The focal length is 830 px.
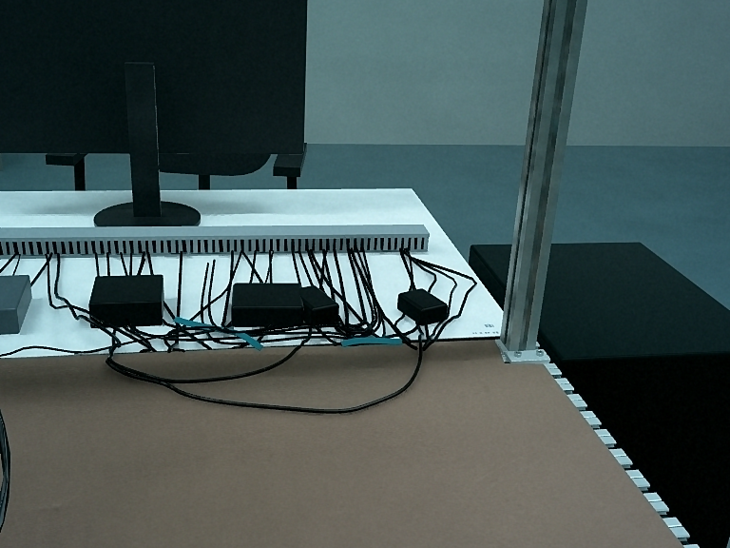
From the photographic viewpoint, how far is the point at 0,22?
1417 mm

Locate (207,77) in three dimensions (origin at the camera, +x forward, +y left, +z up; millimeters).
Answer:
(1514, 288, 359)

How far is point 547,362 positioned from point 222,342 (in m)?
0.453

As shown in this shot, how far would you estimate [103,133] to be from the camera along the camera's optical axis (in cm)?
152.1

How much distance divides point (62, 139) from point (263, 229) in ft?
1.348

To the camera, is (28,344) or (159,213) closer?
(28,344)

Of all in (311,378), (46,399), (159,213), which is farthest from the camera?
(159,213)

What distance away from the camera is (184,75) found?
1.505m

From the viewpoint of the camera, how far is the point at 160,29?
1.467 m

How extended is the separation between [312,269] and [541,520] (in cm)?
69.8

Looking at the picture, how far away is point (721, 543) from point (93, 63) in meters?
1.473

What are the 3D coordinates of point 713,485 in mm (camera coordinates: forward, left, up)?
(1522, -641, -389)

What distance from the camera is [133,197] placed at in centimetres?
155.7

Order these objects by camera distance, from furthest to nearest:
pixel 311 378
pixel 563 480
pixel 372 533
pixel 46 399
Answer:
pixel 311 378, pixel 46 399, pixel 563 480, pixel 372 533

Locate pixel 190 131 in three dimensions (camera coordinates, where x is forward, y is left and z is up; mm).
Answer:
(1547, 326, 266)

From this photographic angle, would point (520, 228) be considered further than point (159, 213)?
No

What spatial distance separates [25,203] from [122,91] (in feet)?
1.117

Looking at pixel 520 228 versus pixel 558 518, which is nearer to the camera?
pixel 558 518

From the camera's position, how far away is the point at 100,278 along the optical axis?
4.077 ft

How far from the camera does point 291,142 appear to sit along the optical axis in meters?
1.589

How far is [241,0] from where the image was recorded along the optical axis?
147.1cm

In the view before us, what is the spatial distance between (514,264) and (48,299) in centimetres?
70.1

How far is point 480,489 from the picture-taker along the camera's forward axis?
868 millimetres
